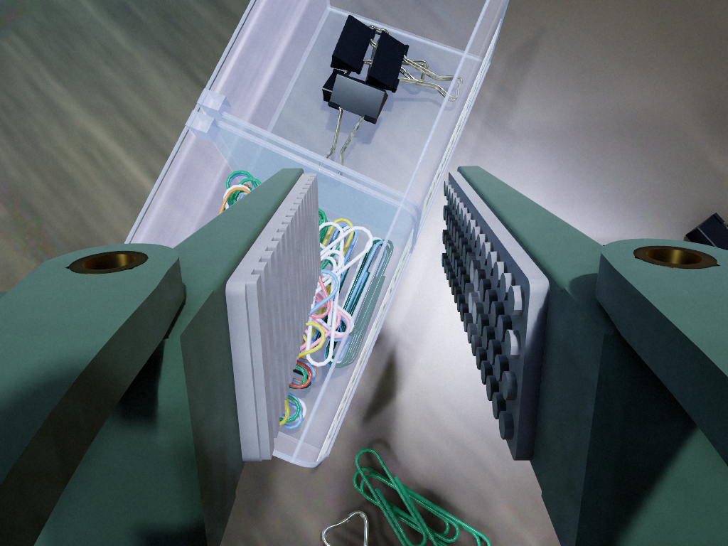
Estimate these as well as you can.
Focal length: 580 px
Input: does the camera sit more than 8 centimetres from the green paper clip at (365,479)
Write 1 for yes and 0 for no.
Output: 1
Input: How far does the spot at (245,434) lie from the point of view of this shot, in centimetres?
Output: 6.3 centimetres.
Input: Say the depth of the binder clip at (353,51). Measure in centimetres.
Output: About 22.1 centimetres.
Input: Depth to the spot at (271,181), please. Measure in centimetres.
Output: The depth is 10.6 centimetres.
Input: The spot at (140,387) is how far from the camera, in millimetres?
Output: Roughly 45 millimetres from the viewpoint.
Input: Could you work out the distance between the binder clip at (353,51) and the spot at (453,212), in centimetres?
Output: Estimated: 13.1 centimetres.
